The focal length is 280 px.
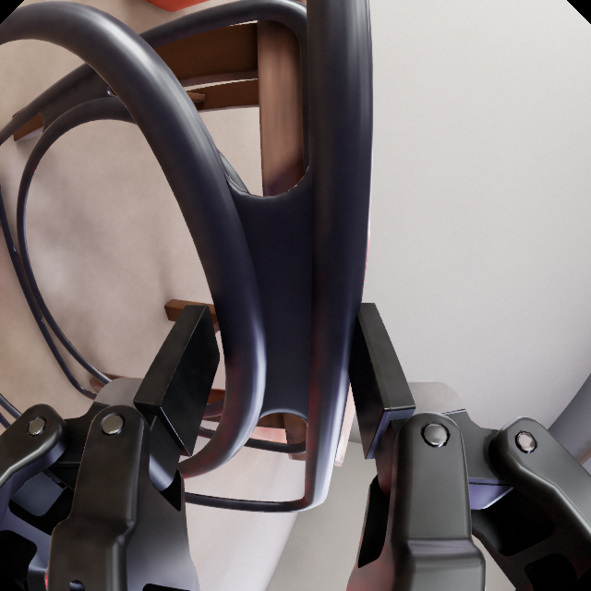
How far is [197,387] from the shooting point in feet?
0.213

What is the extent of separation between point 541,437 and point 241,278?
0.241 feet

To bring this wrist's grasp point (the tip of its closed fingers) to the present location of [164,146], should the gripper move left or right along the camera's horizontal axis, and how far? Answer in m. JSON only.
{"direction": "left", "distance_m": 0.024}

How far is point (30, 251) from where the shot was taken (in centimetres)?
20.1

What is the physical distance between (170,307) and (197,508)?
1.932 feet

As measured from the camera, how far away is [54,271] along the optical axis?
0.777 feet

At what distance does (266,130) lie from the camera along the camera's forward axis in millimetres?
112

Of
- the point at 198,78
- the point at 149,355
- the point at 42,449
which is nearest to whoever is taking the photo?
the point at 42,449

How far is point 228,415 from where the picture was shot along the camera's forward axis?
9.2cm

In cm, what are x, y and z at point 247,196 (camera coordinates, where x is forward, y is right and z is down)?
(5.9, -1.1, -2.2)

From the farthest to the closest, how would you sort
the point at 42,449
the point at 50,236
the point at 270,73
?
1. the point at 50,236
2. the point at 270,73
3. the point at 42,449

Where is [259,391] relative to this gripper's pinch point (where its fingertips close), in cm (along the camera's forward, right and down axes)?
(0.2, -0.7, 2.0)

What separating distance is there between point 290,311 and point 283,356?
16 millimetres

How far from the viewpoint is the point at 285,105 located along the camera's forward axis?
105 mm

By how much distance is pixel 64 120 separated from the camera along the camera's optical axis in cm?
10.6

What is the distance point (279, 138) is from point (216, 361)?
9.9cm

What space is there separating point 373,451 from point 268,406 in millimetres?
48

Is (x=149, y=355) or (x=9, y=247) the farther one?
(x=149, y=355)

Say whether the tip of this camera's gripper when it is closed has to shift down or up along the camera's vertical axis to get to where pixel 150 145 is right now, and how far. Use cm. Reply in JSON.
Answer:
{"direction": "up", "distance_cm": 4.5}

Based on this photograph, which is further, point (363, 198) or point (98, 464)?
point (363, 198)

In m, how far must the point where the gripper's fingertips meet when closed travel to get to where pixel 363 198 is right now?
0.047

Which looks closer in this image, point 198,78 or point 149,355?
point 198,78

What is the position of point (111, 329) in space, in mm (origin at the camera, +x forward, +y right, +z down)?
(334, -264, 48)

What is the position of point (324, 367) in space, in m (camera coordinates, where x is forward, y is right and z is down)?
(0.078, 0.008, 0.021)

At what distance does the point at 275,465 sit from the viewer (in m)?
1.277

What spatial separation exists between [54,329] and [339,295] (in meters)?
0.302

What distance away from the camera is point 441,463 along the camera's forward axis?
32 millimetres
